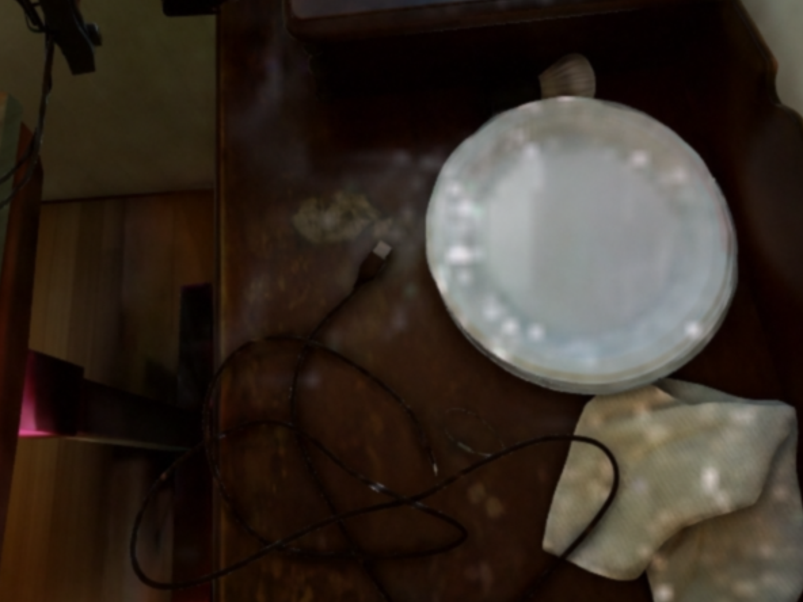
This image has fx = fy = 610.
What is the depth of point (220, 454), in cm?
49.4
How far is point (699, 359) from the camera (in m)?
0.51
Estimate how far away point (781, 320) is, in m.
0.49
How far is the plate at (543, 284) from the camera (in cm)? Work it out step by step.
True size ≈ 25.0 cm
Opposite edges: (473, 133), (687, 347)
Size in the image = √((687 − 473)² + (347 − 133)²) = 303 px
Distance = focal length × true size ÷ size in the image = 610 × 25.0 ÷ 303 = 50.3 cm
